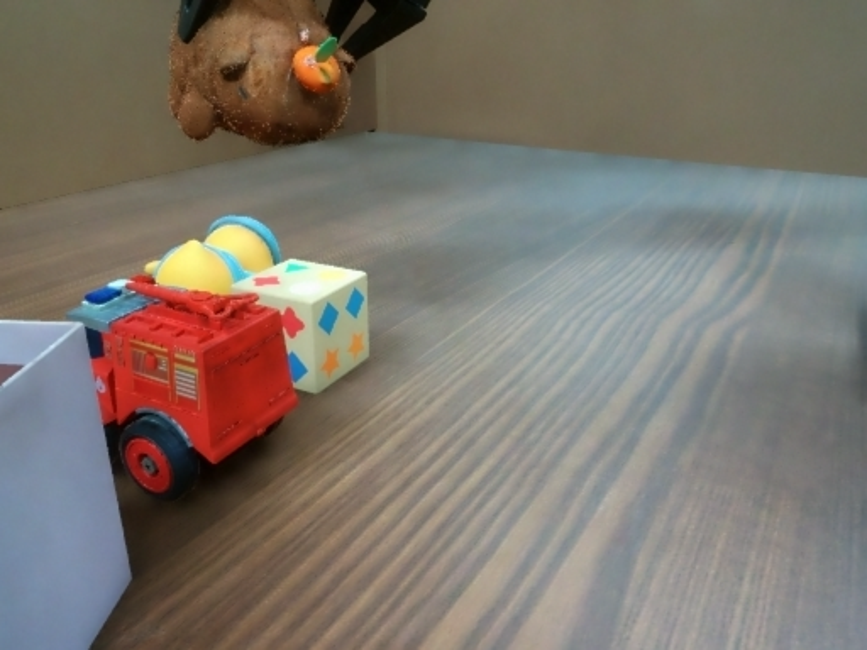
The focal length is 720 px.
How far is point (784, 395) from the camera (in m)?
0.36
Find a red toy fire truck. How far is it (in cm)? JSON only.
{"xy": [156, 352], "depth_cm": 25.8}
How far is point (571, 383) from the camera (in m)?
0.37
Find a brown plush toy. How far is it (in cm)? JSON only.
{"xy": [276, 61], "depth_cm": 34.5}
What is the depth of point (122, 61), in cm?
76.6
